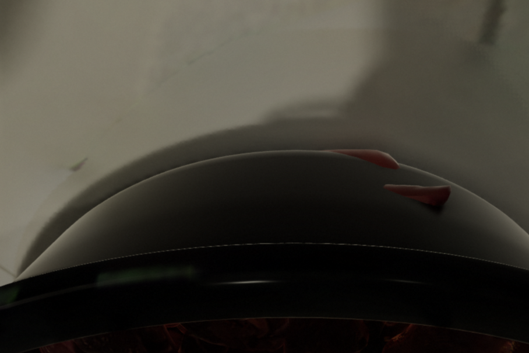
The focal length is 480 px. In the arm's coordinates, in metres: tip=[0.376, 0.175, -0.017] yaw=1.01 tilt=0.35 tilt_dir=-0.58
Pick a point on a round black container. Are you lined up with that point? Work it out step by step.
Round black container: at (226, 232)
Where the gripper would land: (283, 221)
Gap right in the image ≈ -0.018 m
Gap up in the image ≈ 0.014 m (as if seen from straight overhead; perspective puts the point's pixel below the landing spot)
Image right, in the arm's axes = (cos(yaw), sin(yaw)) = (cos(1.01), sin(1.01)) = (0.532, 0.847)
Image up, in the arm's axes = (-sin(yaw), cos(yaw)) = (-0.847, 0.532)
Move = gap right × image right + gap up × image up = -0.018 × (0.532, 0.847) + 0.014 × (-0.847, 0.532) = (-0.021, -0.008) m
Target = tip + move = (0.376, 0.175) + (-0.021, -0.008) = (0.355, 0.167) m
Length of the move = √((-0.021)² + (-0.008)²) = 0.022 m
Lined up (within 0.02 m)? 0.022 ≥ 0.02, so no
